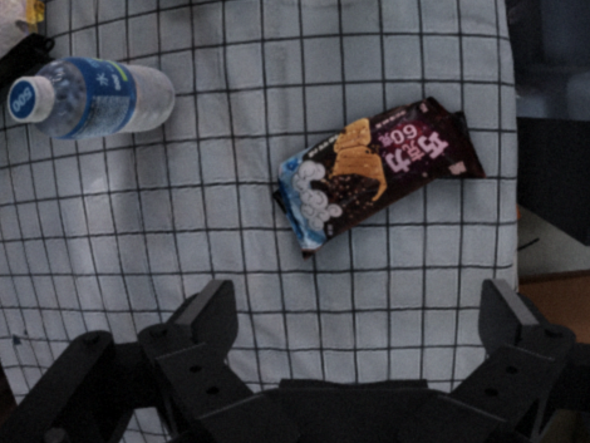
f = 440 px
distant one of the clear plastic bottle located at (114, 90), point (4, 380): Point (4, 380)
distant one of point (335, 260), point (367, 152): Point (335, 260)
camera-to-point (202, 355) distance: 0.087 m
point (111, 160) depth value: 0.461 m
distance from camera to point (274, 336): 0.483 m
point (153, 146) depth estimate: 0.449 m
